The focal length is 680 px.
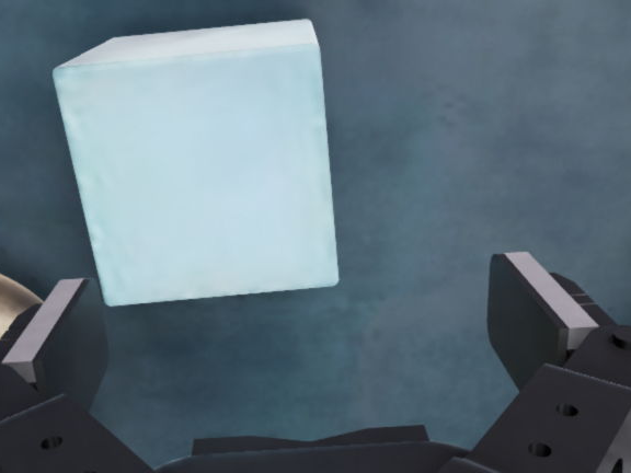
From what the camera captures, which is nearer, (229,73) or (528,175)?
(229,73)

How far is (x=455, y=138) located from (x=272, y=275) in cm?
9.8

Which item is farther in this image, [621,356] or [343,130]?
[343,130]

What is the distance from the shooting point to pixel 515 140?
25.9 centimetres

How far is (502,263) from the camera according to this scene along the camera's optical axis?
0.466ft

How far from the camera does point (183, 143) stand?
186 millimetres

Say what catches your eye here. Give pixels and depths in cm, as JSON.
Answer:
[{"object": "light blue cube block", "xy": [207, 139], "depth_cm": 18.5}]

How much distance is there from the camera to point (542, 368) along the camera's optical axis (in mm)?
92

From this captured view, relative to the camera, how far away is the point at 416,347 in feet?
0.961

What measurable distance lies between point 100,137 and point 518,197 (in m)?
0.161

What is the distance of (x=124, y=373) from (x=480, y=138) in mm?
177

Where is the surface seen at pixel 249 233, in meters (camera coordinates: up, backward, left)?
(0.001, -0.197, 0.019)

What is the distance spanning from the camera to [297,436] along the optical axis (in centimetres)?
30.9

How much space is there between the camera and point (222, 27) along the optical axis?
234 mm

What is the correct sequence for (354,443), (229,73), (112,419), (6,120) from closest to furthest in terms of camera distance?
1. (354,443)
2. (229,73)
3. (6,120)
4. (112,419)

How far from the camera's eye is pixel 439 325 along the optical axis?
0.289m

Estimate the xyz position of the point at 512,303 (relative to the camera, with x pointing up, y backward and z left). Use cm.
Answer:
(-1.3, -13.7, -3.9)

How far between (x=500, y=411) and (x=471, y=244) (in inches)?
3.29
